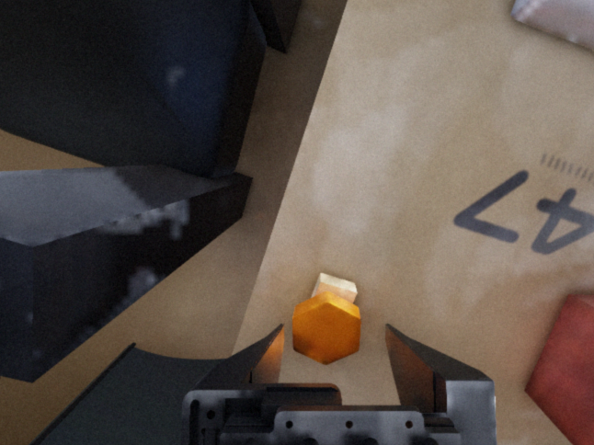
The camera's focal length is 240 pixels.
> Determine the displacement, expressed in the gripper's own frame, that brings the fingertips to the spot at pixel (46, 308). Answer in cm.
Left by 24.5cm, then up by 1.0cm, then forward by 2.8cm.
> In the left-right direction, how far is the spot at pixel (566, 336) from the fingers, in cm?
Right by 18.8cm.
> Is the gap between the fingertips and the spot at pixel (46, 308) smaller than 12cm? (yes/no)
No.
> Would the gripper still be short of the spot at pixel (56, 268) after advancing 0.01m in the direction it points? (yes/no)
Yes.
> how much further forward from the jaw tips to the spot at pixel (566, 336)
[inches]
About 0.7in.
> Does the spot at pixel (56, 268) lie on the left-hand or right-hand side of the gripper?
Left.
